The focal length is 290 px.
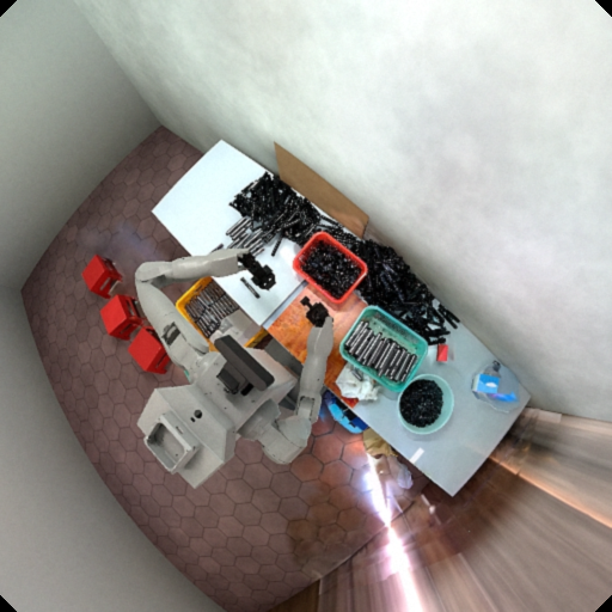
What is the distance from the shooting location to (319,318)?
126.7 centimetres

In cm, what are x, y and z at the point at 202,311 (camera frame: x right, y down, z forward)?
(-75.1, 3.9, 201.9)

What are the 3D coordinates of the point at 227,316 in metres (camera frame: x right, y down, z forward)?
(-0.557, 0.072, 2.013)

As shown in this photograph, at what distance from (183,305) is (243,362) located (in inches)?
62.03

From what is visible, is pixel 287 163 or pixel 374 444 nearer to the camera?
pixel 287 163

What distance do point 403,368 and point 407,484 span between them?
121.4 centimetres

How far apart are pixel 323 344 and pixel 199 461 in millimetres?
731

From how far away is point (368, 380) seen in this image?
4.574 feet

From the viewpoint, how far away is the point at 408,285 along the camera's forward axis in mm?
1440

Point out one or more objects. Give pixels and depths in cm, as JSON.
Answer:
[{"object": "white cloth", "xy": [350, 383], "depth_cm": 141.0}, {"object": "blue tissue pack", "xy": [482, 380], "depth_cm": 130.1}]

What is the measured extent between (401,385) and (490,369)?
550mm

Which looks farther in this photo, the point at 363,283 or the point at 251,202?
the point at 251,202

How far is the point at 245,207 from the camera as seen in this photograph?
1.64 metres

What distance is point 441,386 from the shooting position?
1343mm

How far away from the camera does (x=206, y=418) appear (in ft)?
2.22

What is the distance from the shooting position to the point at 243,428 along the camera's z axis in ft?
2.57

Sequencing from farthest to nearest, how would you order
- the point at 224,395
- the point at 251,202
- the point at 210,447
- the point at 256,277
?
the point at 251,202, the point at 256,277, the point at 224,395, the point at 210,447

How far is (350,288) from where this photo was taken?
1.43 metres
